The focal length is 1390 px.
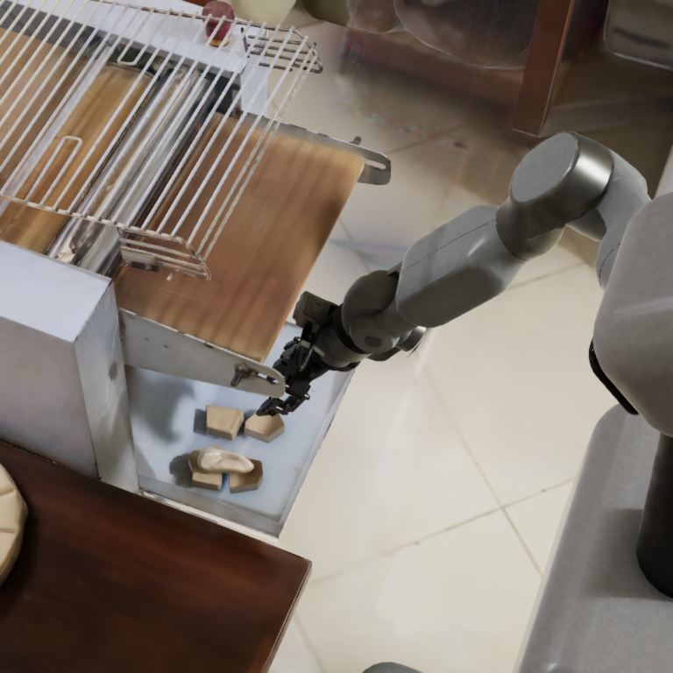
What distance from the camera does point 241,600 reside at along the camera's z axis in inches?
61.60

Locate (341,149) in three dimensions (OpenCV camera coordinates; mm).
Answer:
(6, -229, 1698)

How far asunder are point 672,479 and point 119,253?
2.761 feet

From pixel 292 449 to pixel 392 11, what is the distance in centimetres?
150.3

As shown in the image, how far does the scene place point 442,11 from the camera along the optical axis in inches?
122.86

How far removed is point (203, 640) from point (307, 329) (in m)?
0.43

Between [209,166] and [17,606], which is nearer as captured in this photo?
[17,606]

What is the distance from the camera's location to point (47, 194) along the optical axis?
146.4 centimetres

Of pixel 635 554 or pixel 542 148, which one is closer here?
pixel 635 554

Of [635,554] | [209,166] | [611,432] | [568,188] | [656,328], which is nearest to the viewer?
[656,328]

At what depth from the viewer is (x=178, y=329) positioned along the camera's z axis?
5.036 feet

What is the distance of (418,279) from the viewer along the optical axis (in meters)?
1.63

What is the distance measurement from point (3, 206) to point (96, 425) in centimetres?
27.3

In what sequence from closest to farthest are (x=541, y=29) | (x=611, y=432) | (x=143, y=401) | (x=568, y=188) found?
(x=611, y=432) → (x=568, y=188) → (x=143, y=401) → (x=541, y=29)

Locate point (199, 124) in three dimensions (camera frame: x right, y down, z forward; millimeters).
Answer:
(-176, -272, 1787)

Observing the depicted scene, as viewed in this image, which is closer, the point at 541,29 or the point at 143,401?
the point at 143,401

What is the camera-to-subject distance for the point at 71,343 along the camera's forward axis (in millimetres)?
1455

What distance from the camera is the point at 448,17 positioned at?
313.2cm

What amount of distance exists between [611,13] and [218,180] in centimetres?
180.1

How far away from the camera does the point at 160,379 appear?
2.08 m

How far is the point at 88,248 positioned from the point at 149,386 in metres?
0.55

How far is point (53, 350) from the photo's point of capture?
1482 millimetres

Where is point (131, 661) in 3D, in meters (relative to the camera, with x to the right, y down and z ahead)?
(-0.225, 0.355, 1.520)
